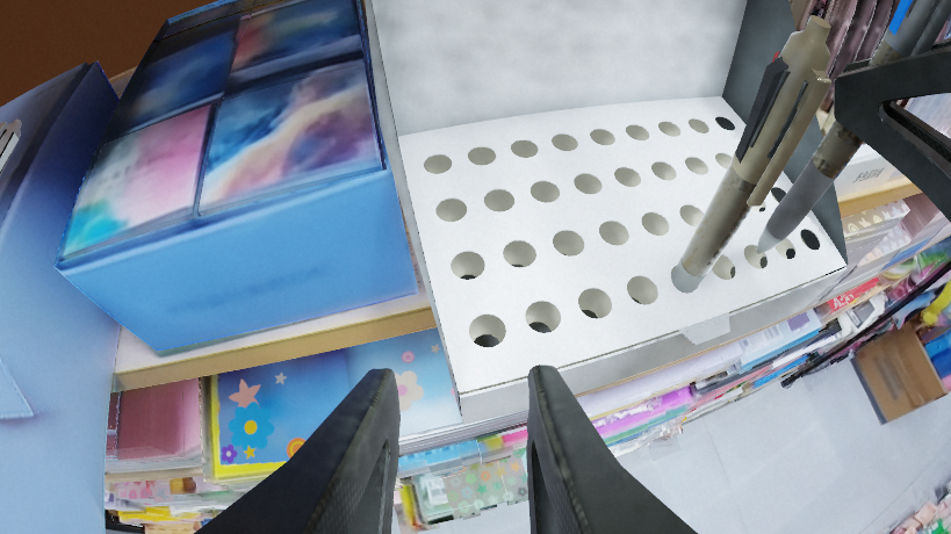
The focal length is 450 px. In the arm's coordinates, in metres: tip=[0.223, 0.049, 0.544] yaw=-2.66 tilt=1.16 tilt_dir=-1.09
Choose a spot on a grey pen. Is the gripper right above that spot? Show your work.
Grey pen: pixel (914, 12)
Where the gripper would land: (475, 503)
Offset right in the picture ~ 0.110 m
Offset up in the picture ~ 0.057 m
Picture right, in the arm's axes = (cos(yaw), sin(yaw)) = (cos(-2.66), sin(-2.66)) = (-0.886, -0.463)
Picture up, in the arm's axes = (-sin(yaw), cos(yaw)) = (0.463, -0.886)
Move = offset right * picture right + offset up * picture up = 0.110 * (-0.886, -0.463) + 0.057 * (0.463, -0.886) = (-0.071, -0.101) m
Goal = tip + move = (0.223, 0.049) + (-0.071, -0.101) = (0.152, -0.052) m
Length of the move = sqrt((-0.071)**2 + (-0.101)**2) = 0.123 m
Lined up (within 0.02 m)? 0.123 >= 0.02, so no
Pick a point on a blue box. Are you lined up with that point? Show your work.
Blue box: pixel (355, 228)
Where the gripper would land: (475, 503)
Offset right in the picture ~ -0.038 m
Offset up in the picture ~ 0.061 m
Picture right, in the arm's axes = (cos(yaw), sin(yaw)) = (cos(-2.66), sin(-2.66)) = (-0.886, -0.463)
Picture up, in the arm's axes = (-sin(yaw), cos(yaw)) = (0.463, -0.886)
Move = offset right * picture right + offset up * picture up = -0.038 * (-0.886, -0.463) + 0.061 * (0.463, -0.886) = (0.062, -0.036) m
Goal = tip + move = (0.223, 0.049) + (0.062, -0.036) = (0.285, 0.013) m
Length of the move = sqrt(0.062**2 + (-0.036)**2) = 0.072 m
Lined up (within 0.02 m)? 0.072 >= 0.02, so no
